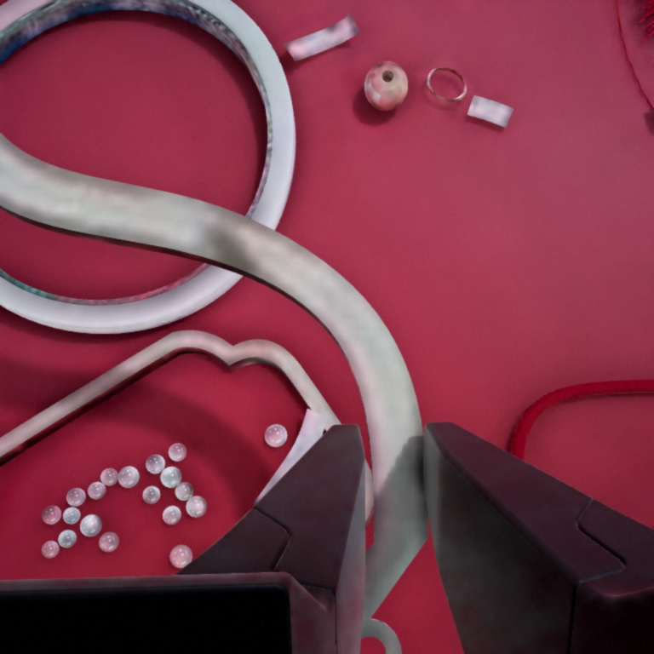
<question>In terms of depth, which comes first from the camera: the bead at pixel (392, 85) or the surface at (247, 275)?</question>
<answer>The surface at (247, 275).</answer>
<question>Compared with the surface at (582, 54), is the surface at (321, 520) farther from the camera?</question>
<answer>No.</answer>
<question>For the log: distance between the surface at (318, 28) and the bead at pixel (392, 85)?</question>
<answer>2.9 centimeters.</answer>
